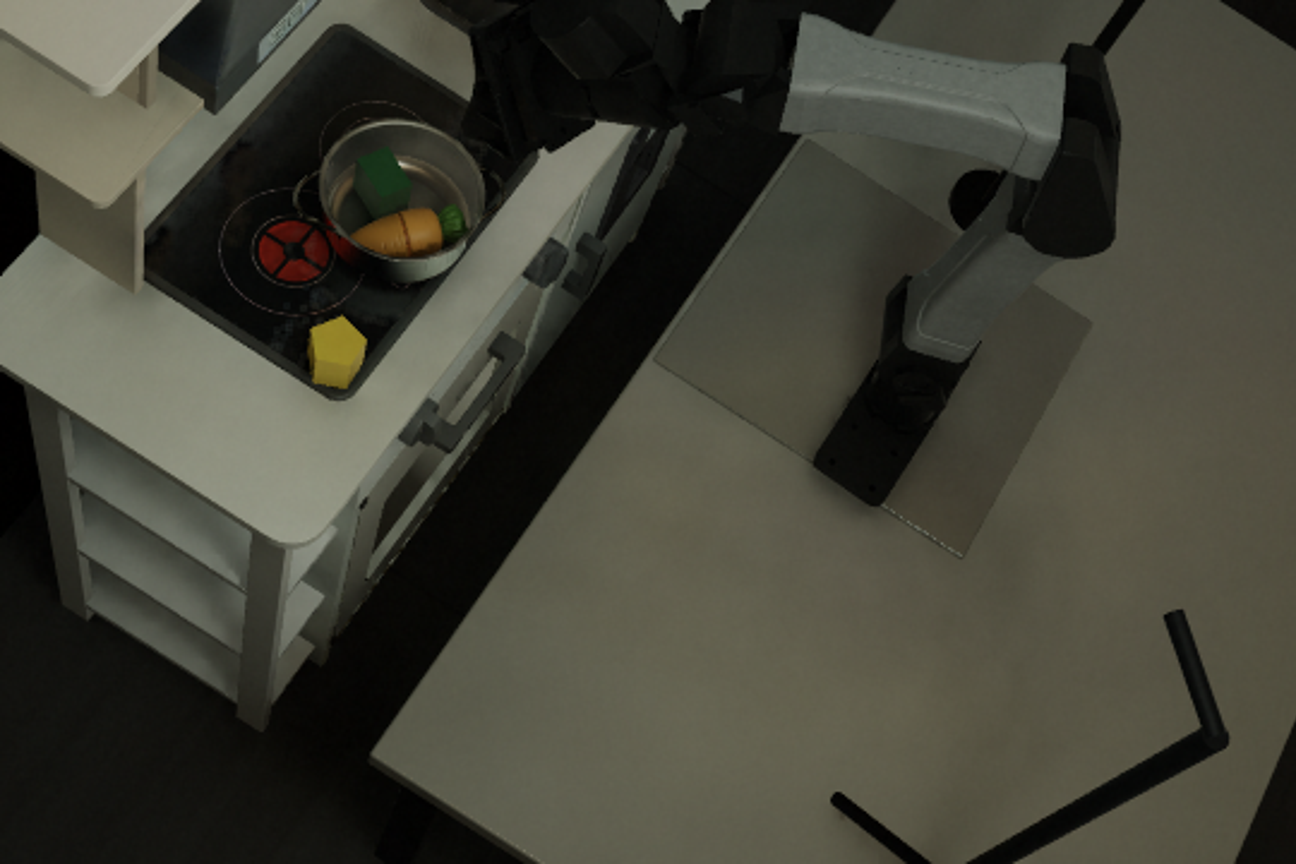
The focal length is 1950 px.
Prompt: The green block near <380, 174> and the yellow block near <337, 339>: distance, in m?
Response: 0.14 m

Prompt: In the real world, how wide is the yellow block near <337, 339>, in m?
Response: 0.04 m

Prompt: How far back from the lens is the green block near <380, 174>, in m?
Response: 1.46 m

